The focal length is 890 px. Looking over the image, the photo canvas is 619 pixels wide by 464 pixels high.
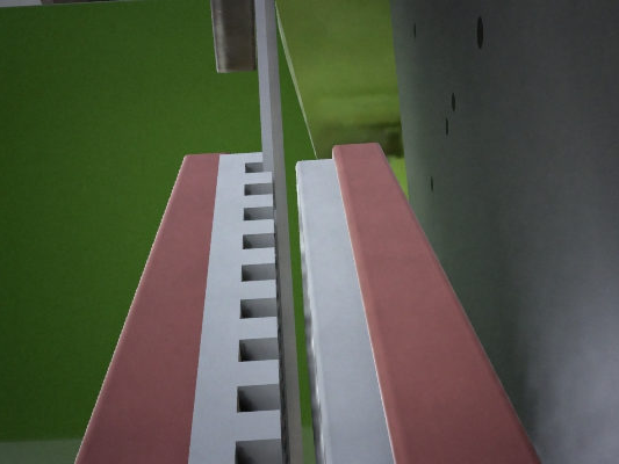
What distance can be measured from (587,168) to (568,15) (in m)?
0.022

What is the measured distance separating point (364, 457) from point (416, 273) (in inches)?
0.61

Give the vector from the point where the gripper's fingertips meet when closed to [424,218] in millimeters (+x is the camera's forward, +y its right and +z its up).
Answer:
(213, 39, 7)

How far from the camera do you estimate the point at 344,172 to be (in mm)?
66

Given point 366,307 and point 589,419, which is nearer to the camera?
point 366,307

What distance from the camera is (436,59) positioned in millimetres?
246

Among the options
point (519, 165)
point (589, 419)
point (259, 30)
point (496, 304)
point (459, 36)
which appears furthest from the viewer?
point (459, 36)

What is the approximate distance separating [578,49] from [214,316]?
8.8 cm

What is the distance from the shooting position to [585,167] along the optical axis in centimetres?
12.0

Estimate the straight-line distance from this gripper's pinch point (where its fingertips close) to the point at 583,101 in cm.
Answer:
6.2

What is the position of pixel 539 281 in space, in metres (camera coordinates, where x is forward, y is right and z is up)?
(0.148, 0.038, -0.008)

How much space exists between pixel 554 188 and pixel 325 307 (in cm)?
9.4

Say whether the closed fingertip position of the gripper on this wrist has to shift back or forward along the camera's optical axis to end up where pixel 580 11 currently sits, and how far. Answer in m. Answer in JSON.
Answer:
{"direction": "forward", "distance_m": 0.045}

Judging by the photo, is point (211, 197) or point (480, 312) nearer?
point (211, 197)

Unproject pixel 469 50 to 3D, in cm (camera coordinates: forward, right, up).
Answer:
(19.7, 3.5, 4.0)

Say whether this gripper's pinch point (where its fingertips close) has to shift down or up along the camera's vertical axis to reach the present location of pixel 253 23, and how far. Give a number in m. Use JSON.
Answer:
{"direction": "up", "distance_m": 0.124}

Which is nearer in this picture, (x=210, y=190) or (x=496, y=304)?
(x=210, y=190)

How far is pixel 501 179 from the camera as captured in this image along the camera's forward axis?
17.2 centimetres

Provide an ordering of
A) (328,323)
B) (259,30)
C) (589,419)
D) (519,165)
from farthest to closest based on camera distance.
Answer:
1. (519,165)
2. (589,419)
3. (259,30)
4. (328,323)

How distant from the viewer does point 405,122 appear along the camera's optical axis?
0.326 m

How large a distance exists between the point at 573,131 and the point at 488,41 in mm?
58

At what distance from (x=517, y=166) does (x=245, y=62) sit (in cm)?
40.6

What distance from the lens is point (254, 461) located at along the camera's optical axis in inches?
1.56

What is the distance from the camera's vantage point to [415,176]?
30.6 centimetres

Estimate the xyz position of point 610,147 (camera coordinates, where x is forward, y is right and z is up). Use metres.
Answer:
(0.110, 0.037, 0.010)

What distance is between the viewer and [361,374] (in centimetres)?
4.5

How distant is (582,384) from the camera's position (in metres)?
0.127
